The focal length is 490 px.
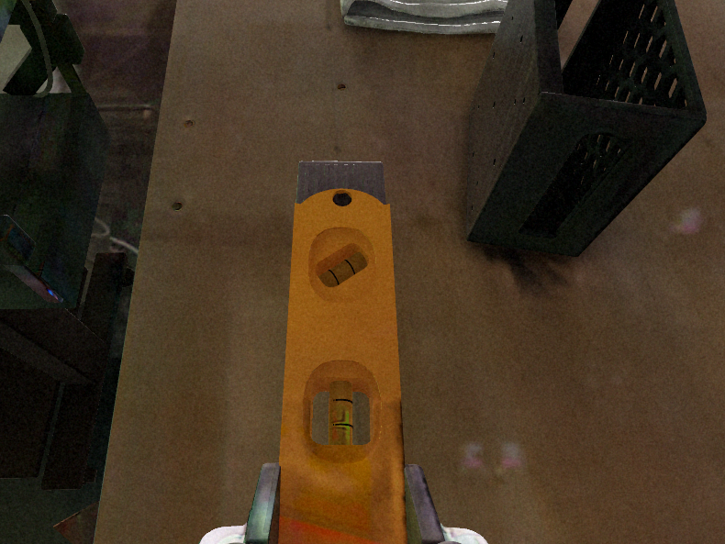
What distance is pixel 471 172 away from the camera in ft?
1.21

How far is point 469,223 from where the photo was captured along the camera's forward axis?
1.148ft

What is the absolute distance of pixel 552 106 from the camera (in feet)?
0.78

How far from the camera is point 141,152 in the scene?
4.700 ft

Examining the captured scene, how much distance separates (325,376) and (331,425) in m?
0.02

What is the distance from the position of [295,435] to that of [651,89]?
0.27m

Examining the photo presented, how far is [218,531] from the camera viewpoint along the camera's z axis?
0.13 m

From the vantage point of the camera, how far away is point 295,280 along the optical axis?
19.1 centimetres

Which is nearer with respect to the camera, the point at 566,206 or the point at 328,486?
the point at 328,486

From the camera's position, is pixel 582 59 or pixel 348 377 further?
pixel 582 59

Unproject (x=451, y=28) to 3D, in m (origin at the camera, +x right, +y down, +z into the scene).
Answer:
(0.081, -0.225, 0.457)

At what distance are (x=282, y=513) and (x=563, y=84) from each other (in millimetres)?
362

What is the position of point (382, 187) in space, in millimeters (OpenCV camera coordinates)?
(8, -38, 219)

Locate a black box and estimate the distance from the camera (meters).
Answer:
[529,101], 0.252 meters

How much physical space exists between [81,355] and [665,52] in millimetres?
1015

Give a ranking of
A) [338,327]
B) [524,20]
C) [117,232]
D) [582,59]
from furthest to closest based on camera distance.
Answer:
[117,232], [582,59], [524,20], [338,327]

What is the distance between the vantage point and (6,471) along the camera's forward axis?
2.969ft

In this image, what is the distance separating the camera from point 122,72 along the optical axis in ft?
5.17
